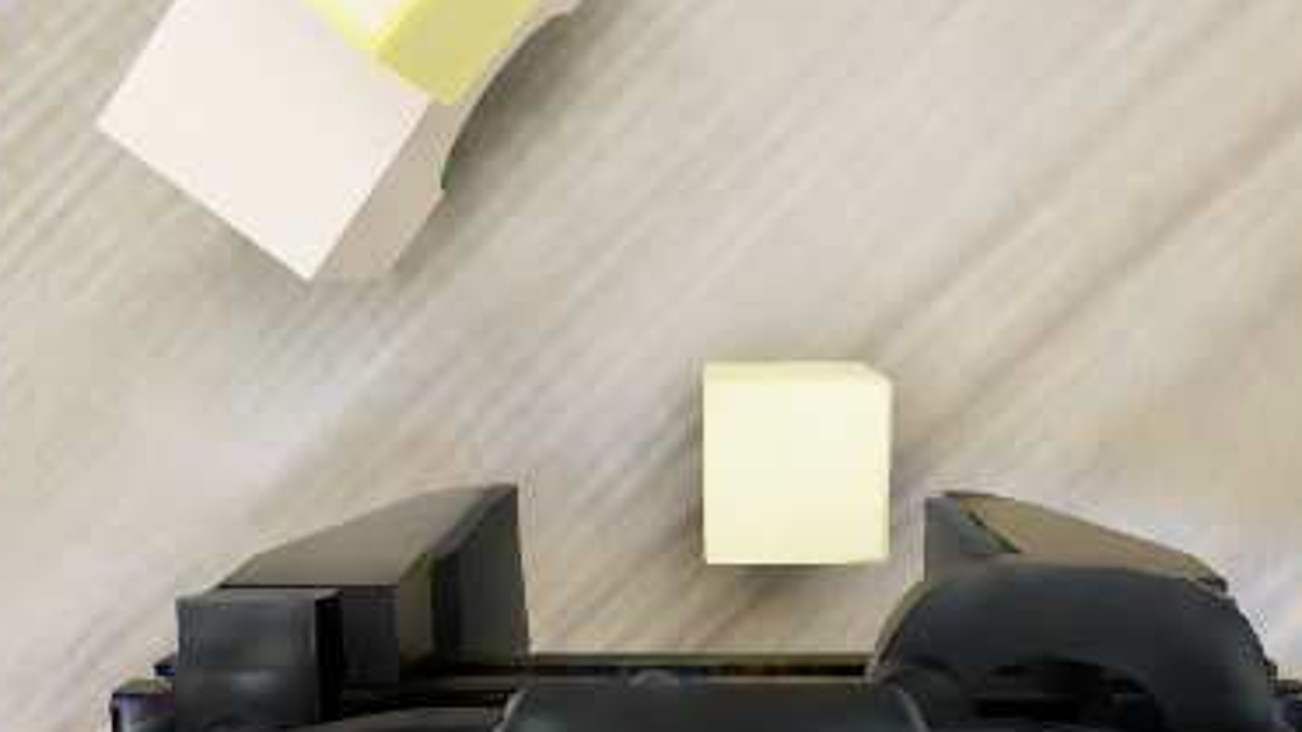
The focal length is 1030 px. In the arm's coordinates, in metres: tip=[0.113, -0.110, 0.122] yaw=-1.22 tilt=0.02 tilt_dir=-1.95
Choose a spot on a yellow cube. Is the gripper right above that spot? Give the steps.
Yellow cube: pixel (771, 474)
Going straight down, the gripper lands at: (723, 530)
Offset right in the image ≈ 0.008 m
Offset up in the image ≈ 0.009 m
Image right, in the arm's axes = (cos(yaw), sin(yaw)) = (cos(-1.22), sin(-1.22)) = (0.344, -0.939)
Image up, in the arm's axes = (-sin(yaw), cos(yaw)) = (0.939, 0.344)
Move = offset right * image right + offset up * image up = 0.008 * (0.344, -0.939) + 0.009 * (0.939, 0.344) = (0.011, -0.004) m
Goal = tip + move = (0.113, -0.110) + (0.011, -0.004) = (0.124, -0.114) m
Length of the move = sqrt(0.011^2 + (-0.004)^2) = 0.012 m
Lined up (within 0.02 m)? 0.012 < 0.02, so yes
